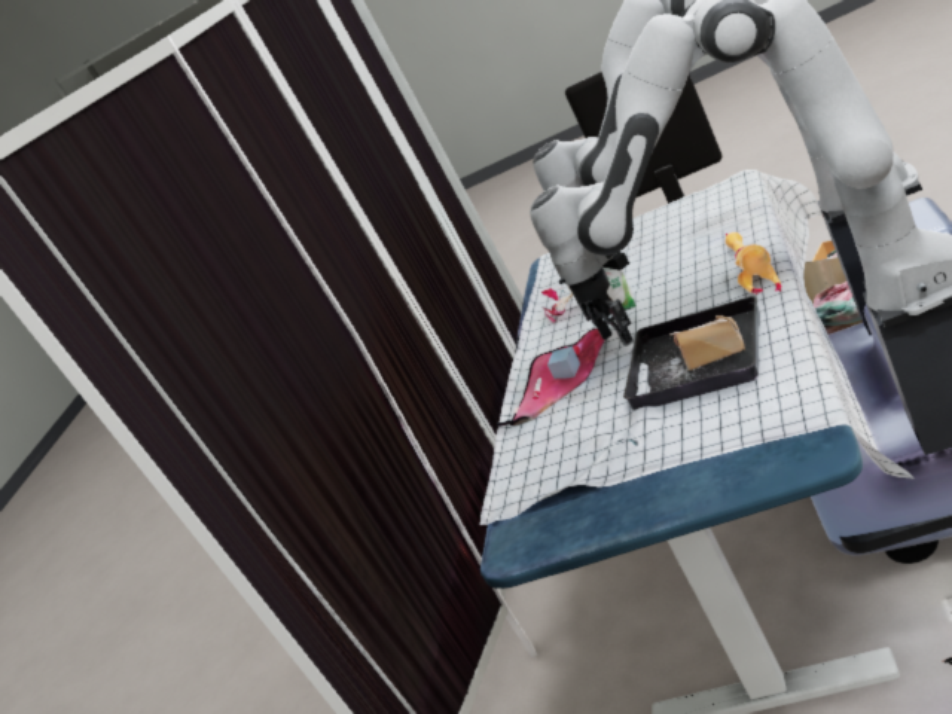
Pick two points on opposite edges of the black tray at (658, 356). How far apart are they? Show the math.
True size ~ 28.4 cm
Opposite edges: (627, 372), (758, 336)
Size in pixels = sqrt((758 - 627)**2 + (372 - 336)**2) = 136 px
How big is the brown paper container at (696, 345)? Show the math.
True size ~ 12.7 cm
Opposite edges: (681, 351), (739, 329)
Size in pixels = sqrt((739 - 681)**2 + (351 - 329)**2) = 62 px
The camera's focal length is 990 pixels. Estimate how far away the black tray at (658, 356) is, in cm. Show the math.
Distance = focal length * true size / size in pixels = 990 * 28.4 / 136 = 206.7 cm
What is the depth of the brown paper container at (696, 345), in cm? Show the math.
Distance = focal length * true size / size in pixels = 990 * 12.7 / 62 = 202.8 cm
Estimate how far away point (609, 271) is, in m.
2.362
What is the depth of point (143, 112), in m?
1.842
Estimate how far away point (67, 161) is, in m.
1.700
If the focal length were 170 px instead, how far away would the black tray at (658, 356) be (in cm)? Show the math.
Distance = focal length * true size / size in pixels = 170 * 28.4 / 136 = 35.5 cm
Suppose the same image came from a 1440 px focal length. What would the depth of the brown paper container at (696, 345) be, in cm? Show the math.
Distance = focal length * true size / size in pixels = 1440 * 12.7 / 62 = 295.0 cm
